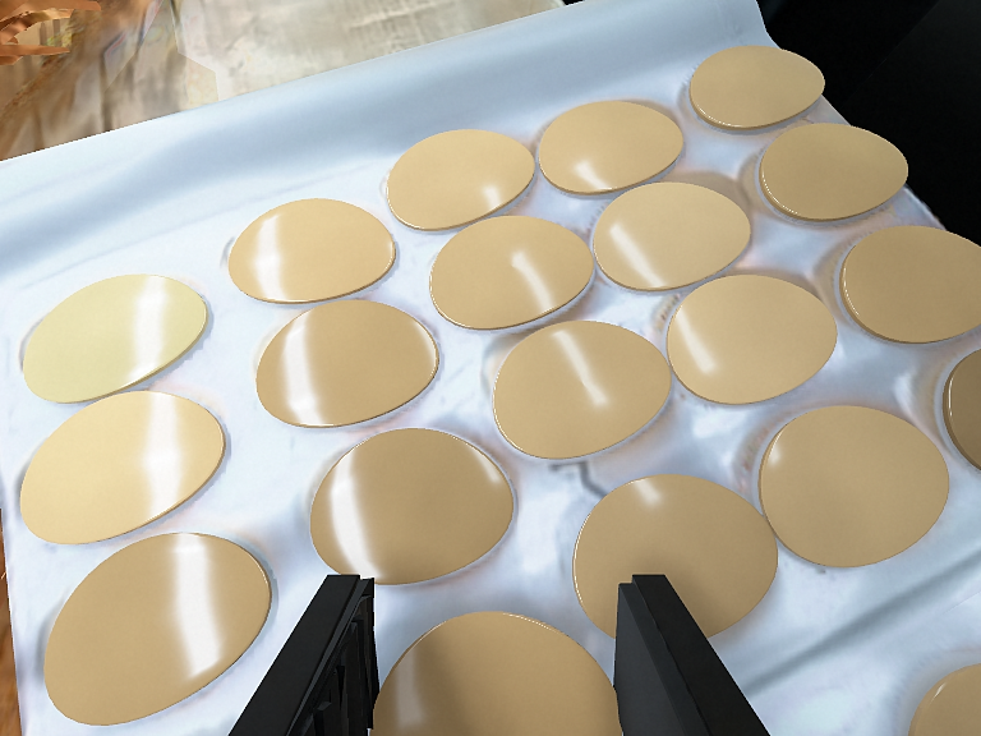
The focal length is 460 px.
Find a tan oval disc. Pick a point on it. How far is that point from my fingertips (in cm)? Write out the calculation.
Where the fingertips would meet: at (495, 640), depth ≈ 9.3 cm
Tan oval disc: at (464, 196), depth ≈ 14.4 cm
Forward = object depth − fingertip depth = 14.4 − 9.3 = 5.1 cm
Right of the fingertips ≈ -0.9 cm
Down from the fingertips ≈ -10.9 cm
Straight-line distance = √(forward² + right² + down²) = √(5.1² + (-0.9)² + (-10.9)²) = 12.1 cm
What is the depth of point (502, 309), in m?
0.131
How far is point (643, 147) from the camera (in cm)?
15.1
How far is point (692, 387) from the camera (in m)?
0.124
